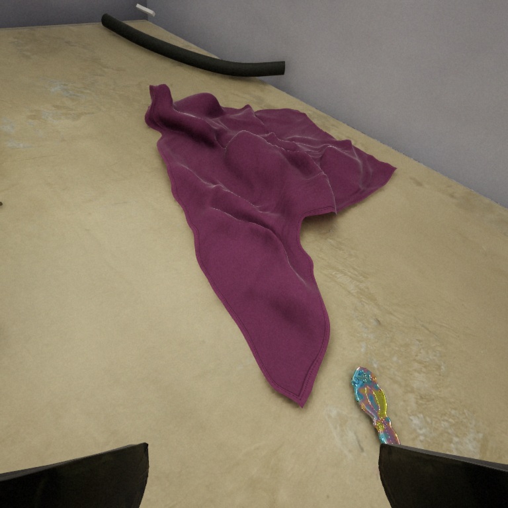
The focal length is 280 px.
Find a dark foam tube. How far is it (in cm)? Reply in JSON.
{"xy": [135, 36], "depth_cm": 54.5}
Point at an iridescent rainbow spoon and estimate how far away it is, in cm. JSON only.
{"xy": [362, 387], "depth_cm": 21.5}
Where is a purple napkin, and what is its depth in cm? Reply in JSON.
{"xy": [262, 206], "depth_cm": 32.0}
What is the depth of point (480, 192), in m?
0.49
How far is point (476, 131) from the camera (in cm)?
44.7
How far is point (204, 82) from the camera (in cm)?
51.1
